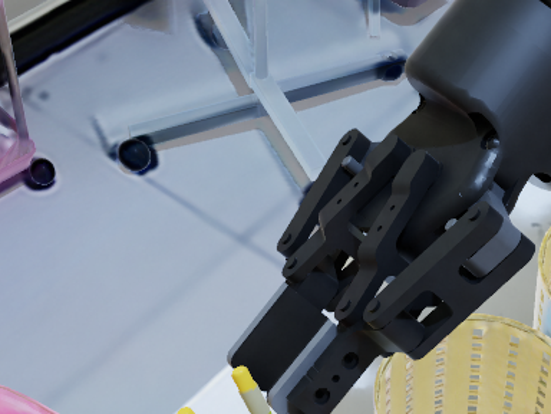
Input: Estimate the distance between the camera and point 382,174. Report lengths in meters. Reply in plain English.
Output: Roughly 0.736 meters from the viewpoint.
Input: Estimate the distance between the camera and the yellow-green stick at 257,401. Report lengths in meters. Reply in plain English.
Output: Roughly 0.735 meters from the viewpoint.
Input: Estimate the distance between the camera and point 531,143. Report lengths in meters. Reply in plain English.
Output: Roughly 0.700 meters from the viewpoint.
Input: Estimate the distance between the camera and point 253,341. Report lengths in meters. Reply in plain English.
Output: Roughly 0.746 meters from the viewpoint.
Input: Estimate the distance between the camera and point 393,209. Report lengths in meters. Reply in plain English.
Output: Roughly 0.708 meters from the viewpoint.
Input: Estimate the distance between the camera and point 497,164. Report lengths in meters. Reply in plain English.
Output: Roughly 0.697 meters from the viewpoint.
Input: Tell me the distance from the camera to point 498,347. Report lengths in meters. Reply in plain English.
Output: 0.826 meters, roughly.
